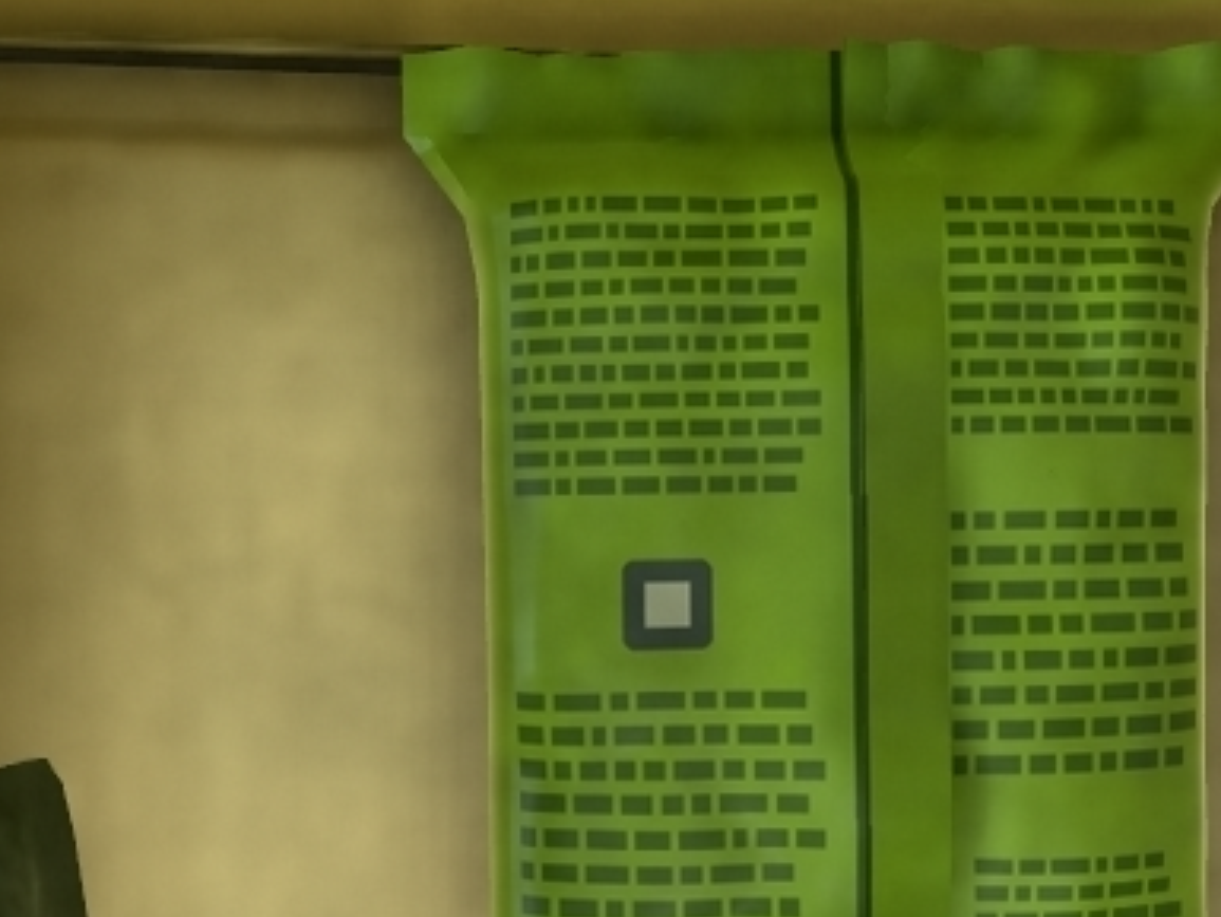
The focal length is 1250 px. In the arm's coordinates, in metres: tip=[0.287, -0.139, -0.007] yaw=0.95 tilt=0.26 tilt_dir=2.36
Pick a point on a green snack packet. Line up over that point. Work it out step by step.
Green snack packet: pixel (756, 556)
Spot straight below the gripper: (815, 741)
Error right in the picture ≈ -0.005 m
Error up in the picture ≈ 0.017 m
Picture right, in the arm's axes = (cos(yaw), sin(yaw)) = (cos(0.95), sin(0.95)) = (0.582, 0.813)
Picture up, in the arm's axes = (-sin(yaw), cos(yaw)) = (-0.813, 0.582)
Move = error right × picture right + error up × picture up = -0.005 × (0.582, 0.813) + 0.017 × (-0.813, 0.582) = (-0.017, 0.006) m
Goal = tip + move = (0.287, -0.139) + (-0.017, 0.006) = (0.270, -0.133) m
Distance to move = √((-0.017)² + 0.006²) = 0.018 m
Already lined up (within 0.02 m)? 0.018 < 0.02, so yes
